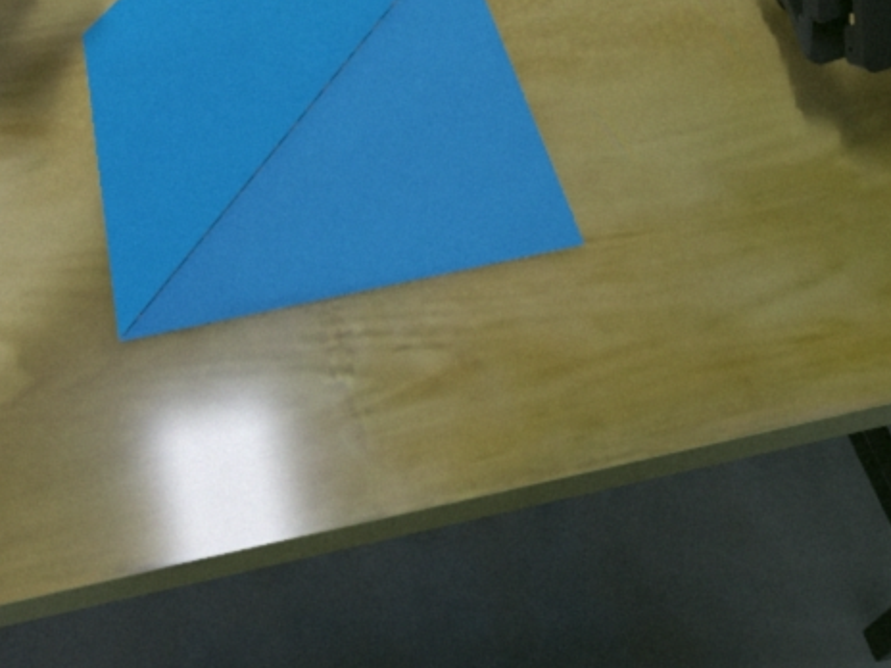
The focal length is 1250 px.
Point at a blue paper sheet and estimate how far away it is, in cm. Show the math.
Location: (221, 62)
Edges: (100, 171), (518, 83)
Size in pixels = sqrt((518 - 100)**2 + (171 - 83)**2) = 427 px
Actual size ~ 20.7 cm
Depth = focal length * actual size / size in pixels = 1250 * 20.7 / 427 = 60.6 cm
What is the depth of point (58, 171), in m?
0.600
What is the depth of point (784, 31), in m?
0.624
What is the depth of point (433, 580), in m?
1.223
